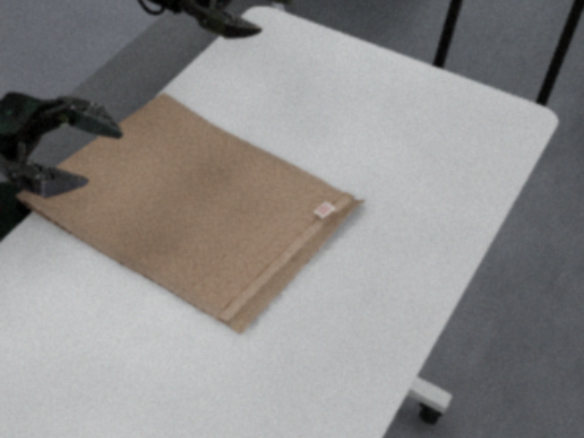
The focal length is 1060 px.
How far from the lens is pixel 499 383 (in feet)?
8.014

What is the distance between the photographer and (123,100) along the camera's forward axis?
3.027 metres

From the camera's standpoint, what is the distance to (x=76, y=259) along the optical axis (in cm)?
146.7

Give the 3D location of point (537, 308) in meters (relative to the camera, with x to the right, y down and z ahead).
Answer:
(0.603, 0.221, 2.639)

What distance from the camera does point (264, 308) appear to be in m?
1.433

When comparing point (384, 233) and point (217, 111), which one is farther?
point (217, 111)

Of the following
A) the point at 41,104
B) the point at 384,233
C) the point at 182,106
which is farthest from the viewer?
the point at 182,106

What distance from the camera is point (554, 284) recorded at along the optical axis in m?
2.709

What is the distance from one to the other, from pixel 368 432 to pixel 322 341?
154mm

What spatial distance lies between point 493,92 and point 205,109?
0.510 meters

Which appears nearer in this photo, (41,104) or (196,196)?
(41,104)

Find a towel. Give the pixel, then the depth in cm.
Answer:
(250, 241), 152.1 cm

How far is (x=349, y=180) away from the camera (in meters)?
1.661

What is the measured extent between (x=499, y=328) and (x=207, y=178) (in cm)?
119.1

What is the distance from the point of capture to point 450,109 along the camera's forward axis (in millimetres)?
1829

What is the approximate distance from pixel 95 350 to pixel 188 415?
0.515 ft

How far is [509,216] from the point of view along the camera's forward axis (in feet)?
9.441

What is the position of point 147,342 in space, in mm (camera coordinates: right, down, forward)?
(-189, 163, 1372)
